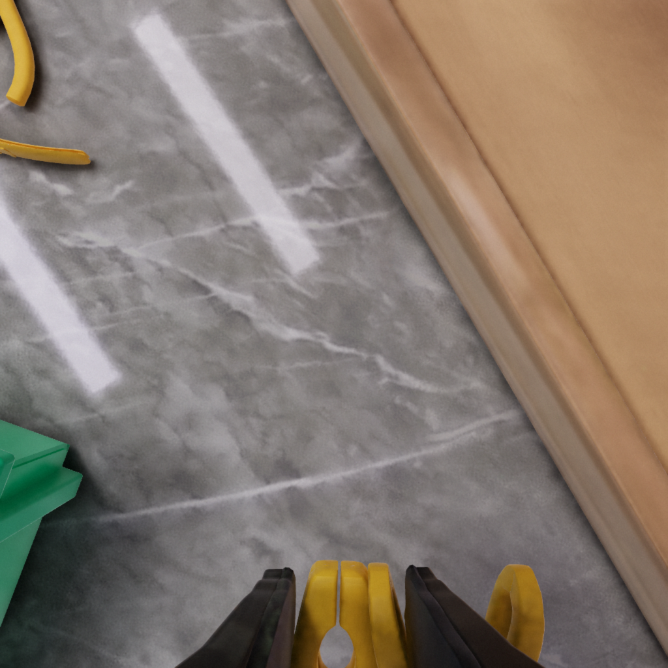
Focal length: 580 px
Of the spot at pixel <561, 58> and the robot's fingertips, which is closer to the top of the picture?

the spot at pixel <561, 58>

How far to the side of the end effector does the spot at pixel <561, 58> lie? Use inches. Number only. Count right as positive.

3.5

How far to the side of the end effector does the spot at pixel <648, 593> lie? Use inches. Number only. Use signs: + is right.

4.4

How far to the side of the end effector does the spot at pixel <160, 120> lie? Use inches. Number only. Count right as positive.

-2.9

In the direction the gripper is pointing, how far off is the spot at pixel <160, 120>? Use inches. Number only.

7.0

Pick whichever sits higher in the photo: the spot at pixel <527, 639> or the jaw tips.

the jaw tips

